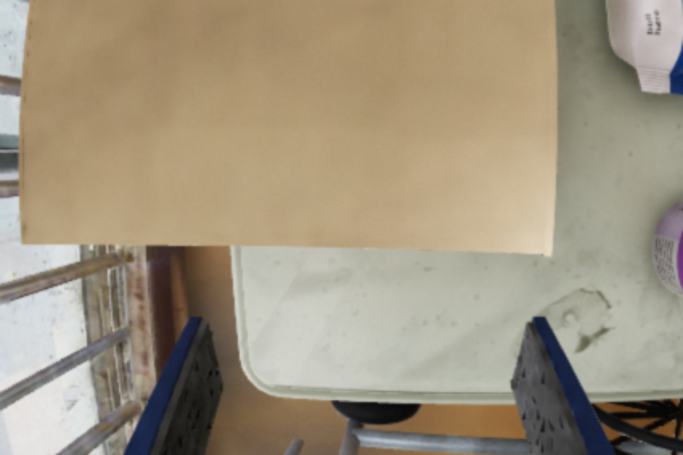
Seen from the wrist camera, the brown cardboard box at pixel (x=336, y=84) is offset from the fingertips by 0.9 cm left.
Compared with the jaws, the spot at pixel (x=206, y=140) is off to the left.
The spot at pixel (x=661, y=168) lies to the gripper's right.
